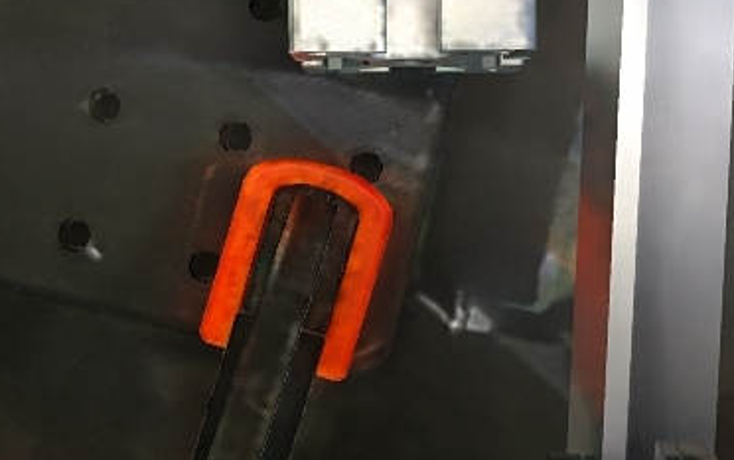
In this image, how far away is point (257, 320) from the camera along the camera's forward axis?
0.224m

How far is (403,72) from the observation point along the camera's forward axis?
9.66 inches

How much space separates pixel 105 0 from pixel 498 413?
0.110 meters

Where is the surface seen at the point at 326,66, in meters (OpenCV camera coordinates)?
(-0.007, -0.029, 0.234)

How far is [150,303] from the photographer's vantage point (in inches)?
9.76

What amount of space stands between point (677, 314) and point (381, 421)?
9.5 centimetres

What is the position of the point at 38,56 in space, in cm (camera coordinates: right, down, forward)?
(-6.2, -3.3, 24.7)

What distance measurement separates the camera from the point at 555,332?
25.8 cm

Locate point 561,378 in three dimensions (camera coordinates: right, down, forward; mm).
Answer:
(39, 30, 258)

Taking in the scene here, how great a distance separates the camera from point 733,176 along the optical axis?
256 millimetres

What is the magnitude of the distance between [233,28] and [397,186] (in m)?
0.043

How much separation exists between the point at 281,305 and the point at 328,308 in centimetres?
1.6

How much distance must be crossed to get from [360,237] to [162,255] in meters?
0.039

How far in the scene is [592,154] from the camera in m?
0.171

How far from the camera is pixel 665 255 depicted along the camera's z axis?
0.580ft

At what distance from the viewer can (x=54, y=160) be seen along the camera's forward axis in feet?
0.813

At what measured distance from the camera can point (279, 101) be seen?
246mm
